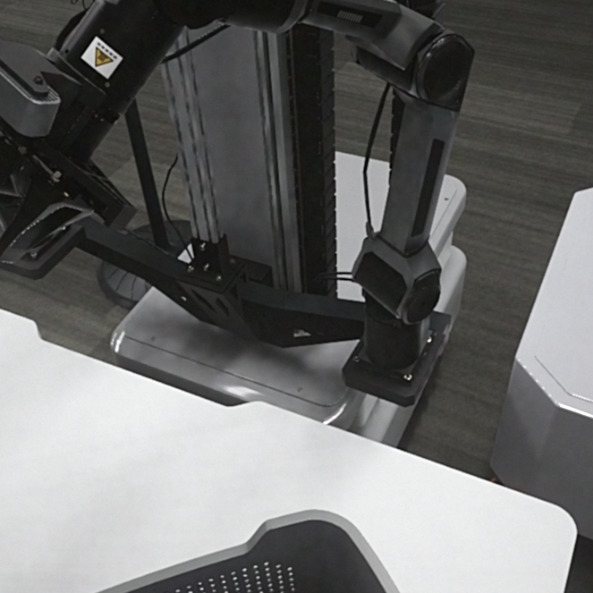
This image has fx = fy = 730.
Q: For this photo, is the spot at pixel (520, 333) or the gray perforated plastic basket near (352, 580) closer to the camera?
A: gray perforated plastic basket near (352, 580)
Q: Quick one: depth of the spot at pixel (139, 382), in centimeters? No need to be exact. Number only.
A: 100
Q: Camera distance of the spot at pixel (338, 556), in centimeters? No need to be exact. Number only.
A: 65
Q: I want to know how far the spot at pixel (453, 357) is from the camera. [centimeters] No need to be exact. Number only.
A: 198
